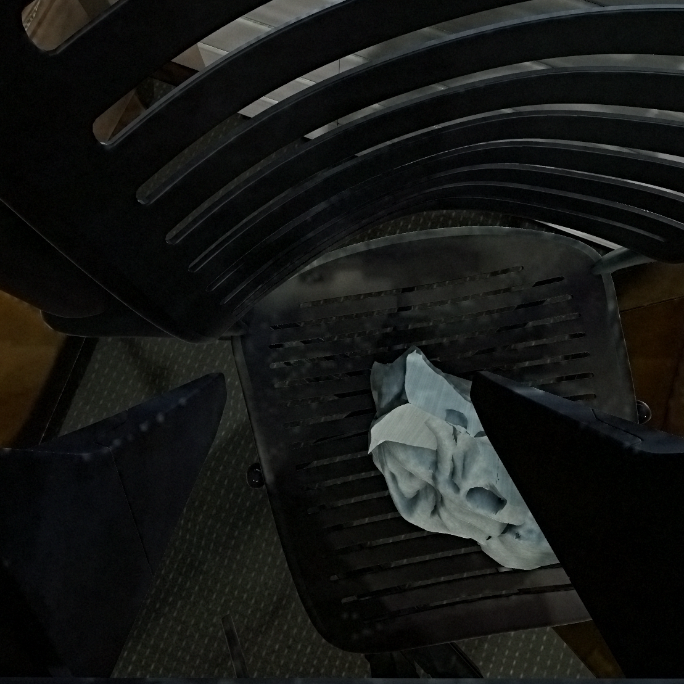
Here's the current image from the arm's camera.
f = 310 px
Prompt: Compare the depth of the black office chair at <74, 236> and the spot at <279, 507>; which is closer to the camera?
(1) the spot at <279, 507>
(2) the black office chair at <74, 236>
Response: 2

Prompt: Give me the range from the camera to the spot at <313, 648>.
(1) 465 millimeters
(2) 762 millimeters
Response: 2

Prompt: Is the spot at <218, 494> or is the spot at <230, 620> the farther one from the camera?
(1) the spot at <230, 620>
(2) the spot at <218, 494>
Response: 2

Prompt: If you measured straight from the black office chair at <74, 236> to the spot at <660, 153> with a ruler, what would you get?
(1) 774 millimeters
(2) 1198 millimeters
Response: 1

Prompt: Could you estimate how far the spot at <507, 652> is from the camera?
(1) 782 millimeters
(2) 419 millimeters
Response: 1

